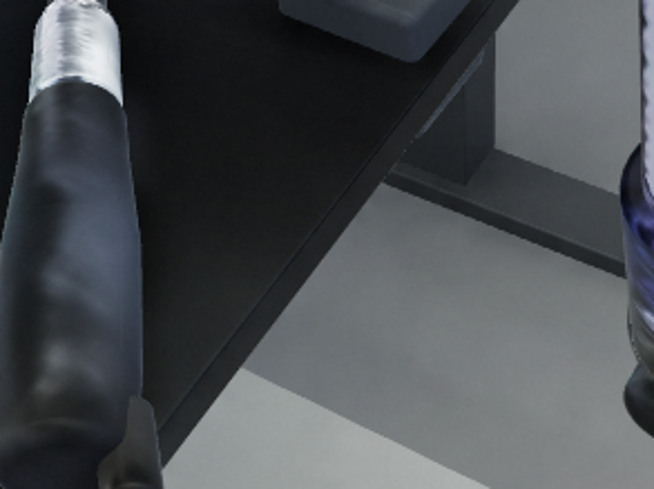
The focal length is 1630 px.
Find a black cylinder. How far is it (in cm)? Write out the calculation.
Pixel: (45, 436)
Edge pixels: (2, 234), (138, 221)
Apparent size = √((138 − 2)² + (234 − 221)²) = 137 px
True size ≈ 3.3 cm
Depth = focal length × true size / apparent size = 1630 × 3.3 / 137 = 39.3 cm
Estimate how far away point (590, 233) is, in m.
1.35
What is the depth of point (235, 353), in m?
0.42
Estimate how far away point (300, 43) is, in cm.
48.9
